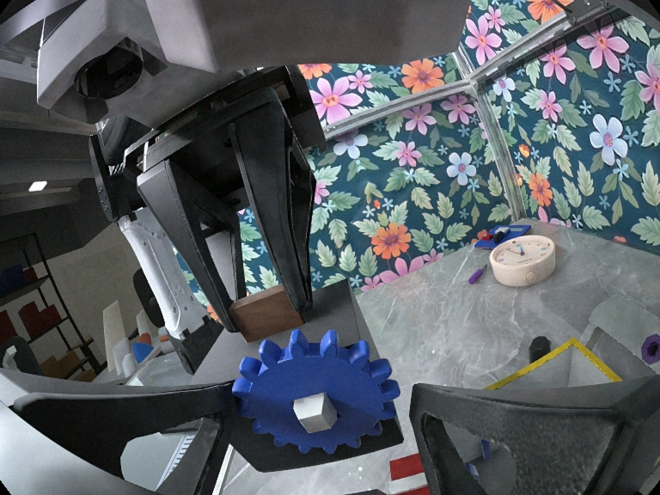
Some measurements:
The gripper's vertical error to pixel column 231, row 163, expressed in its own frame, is 0.098 m up.
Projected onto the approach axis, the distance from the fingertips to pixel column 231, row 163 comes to 0.047 m.
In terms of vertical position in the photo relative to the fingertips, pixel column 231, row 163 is further up.
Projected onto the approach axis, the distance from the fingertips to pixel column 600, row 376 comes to 0.010 m.
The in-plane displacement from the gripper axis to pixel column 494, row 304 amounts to 0.261 m right and 0.028 m down.
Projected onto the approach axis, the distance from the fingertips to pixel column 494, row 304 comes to 0.296 m.
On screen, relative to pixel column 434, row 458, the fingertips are higher.
